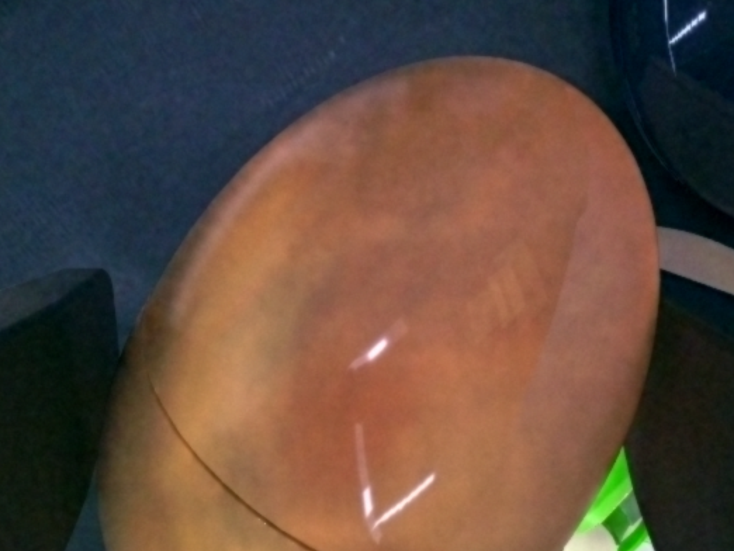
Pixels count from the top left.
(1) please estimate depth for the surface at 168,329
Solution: It's roughly 8.2 centimeters from the lens.
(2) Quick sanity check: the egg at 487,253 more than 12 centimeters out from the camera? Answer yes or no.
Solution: No.
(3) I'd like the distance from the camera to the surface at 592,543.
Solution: About 25.5 centimeters from the camera.
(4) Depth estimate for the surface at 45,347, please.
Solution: 8.1 centimeters, roughly.
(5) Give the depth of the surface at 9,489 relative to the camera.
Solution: That's 7.7 centimeters.
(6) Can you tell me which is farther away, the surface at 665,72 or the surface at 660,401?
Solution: The surface at 665,72.
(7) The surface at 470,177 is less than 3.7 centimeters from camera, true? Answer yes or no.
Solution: No.
